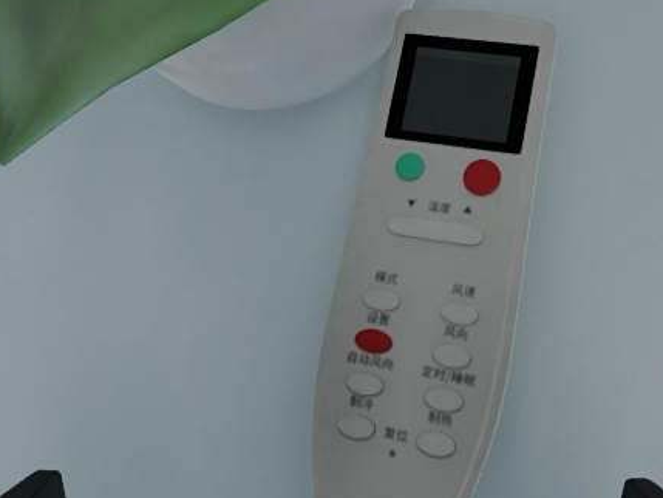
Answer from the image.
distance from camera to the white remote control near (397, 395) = 17.6 cm
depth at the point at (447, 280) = 17.9 cm
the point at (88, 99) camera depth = 8.6 cm
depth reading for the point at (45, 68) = 8.7 cm
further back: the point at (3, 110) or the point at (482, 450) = the point at (482, 450)
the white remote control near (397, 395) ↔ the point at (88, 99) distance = 10.9 cm
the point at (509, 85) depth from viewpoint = 18.5 cm
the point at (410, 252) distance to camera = 18.2 cm
